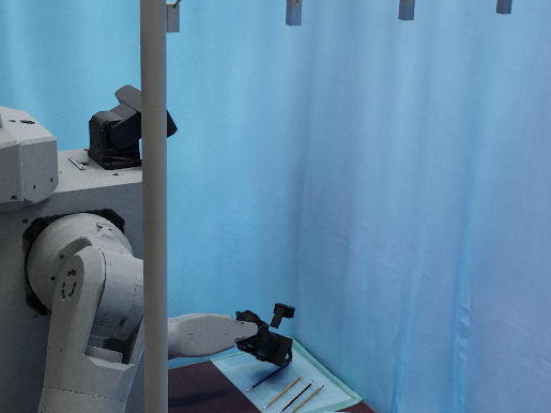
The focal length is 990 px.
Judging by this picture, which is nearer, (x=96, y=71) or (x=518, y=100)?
(x=518, y=100)

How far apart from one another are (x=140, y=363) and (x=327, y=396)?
0.760m

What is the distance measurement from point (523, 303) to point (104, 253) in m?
0.791

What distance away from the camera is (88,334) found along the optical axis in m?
1.289

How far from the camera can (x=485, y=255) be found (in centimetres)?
177.7

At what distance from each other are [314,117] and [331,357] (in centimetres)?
57.1

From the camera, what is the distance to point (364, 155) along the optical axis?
210.4 cm

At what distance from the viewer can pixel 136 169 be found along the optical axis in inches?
59.21

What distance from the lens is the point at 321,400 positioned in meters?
2.217

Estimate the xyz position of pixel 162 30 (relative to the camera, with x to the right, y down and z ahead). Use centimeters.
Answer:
(-10.3, -15.9, 89.0)

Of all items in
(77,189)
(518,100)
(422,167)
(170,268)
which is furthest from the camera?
(170,268)

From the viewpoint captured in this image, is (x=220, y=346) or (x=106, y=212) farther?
(x=220, y=346)

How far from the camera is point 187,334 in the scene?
81.68 inches

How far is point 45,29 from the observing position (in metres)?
1.961

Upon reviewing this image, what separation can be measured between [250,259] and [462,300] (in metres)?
0.649

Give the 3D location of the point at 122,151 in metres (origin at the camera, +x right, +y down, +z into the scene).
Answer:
(-0.236, -0.085, 1.513)

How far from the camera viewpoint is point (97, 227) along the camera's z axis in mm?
1419
